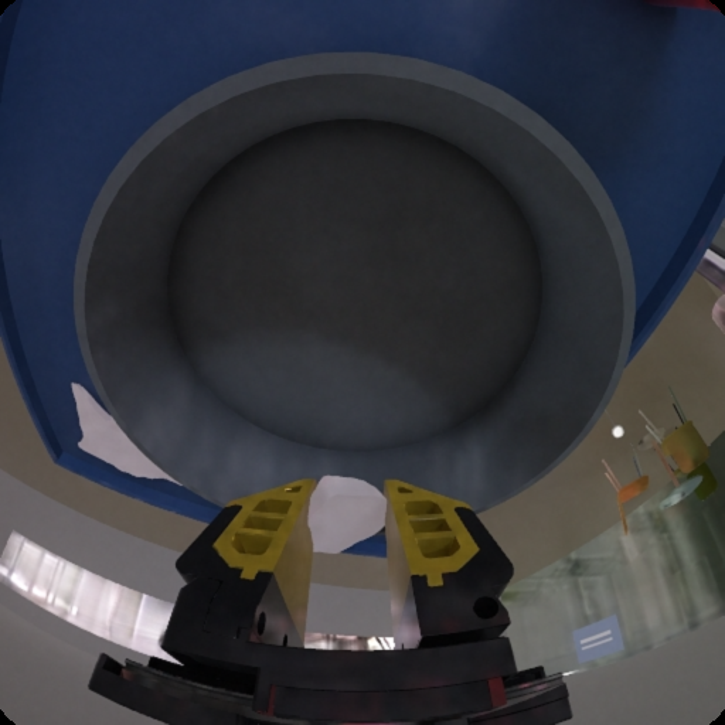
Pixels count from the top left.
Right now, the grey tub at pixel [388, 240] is 0.10 metres from the gripper tips.
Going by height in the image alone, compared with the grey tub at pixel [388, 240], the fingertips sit lower.
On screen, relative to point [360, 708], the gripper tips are higher.
